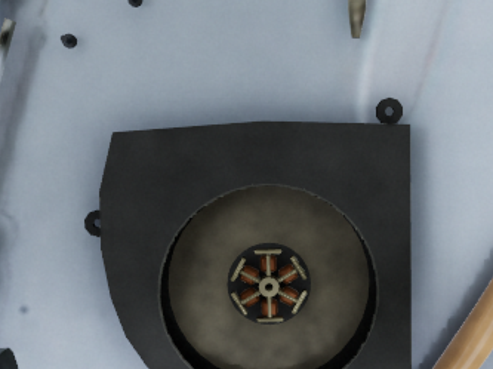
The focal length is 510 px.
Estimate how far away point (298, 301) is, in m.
0.150
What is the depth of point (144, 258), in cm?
14.1
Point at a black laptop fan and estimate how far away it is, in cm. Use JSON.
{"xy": [200, 221], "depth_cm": 15.0}
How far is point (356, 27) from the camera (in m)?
0.142
